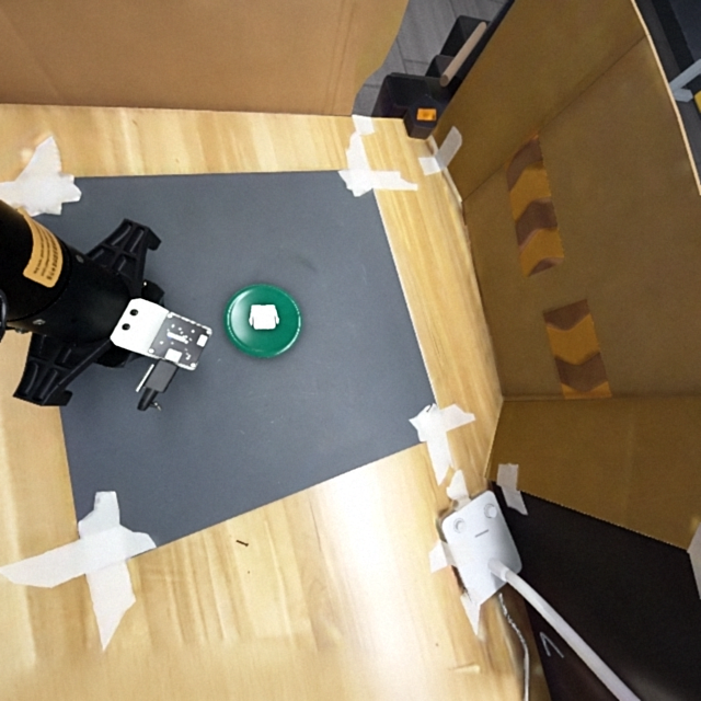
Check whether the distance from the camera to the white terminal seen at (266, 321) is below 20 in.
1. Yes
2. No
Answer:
1. Yes
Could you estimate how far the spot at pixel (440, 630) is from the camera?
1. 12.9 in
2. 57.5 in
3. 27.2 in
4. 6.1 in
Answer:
1. 12.9 in
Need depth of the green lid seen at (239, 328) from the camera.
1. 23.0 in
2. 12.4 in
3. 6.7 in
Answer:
2. 12.4 in
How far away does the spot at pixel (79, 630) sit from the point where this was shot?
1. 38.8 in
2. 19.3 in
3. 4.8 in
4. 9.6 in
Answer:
4. 9.6 in
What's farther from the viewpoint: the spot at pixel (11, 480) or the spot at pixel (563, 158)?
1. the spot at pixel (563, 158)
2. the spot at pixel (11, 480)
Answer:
1. the spot at pixel (563, 158)
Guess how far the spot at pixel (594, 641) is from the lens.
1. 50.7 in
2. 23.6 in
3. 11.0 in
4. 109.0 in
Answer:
3. 11.0 in
